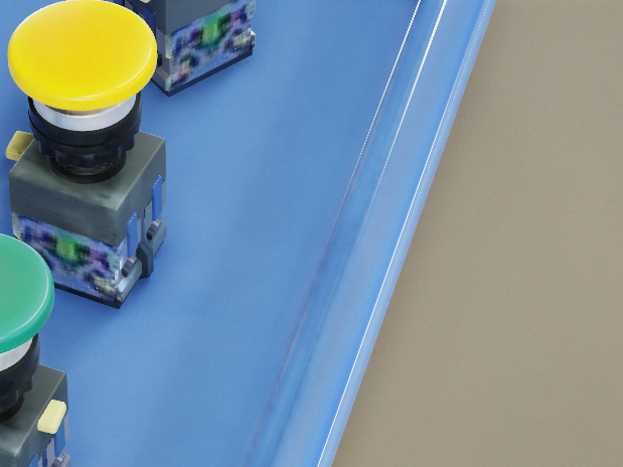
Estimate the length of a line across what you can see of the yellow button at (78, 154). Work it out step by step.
Real span ~ 4.2 cm
Edges: (6, 155), (166, 153)
Span in the image = sqrt((166 - 6)**2 + (155 - 153)**2) = 160 px
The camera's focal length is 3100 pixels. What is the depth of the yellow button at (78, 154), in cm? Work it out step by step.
Depth = focal length * real span / span in the image = 3100 * 4.2 / 160 = 81.4 cm
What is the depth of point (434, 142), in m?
0.826
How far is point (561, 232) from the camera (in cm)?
84.5
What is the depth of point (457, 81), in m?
0.842
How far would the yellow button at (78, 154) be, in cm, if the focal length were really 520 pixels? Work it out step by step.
Depth = focal length * real span / span in the image = 520 * 4.2 / 160 = 13.7 cm
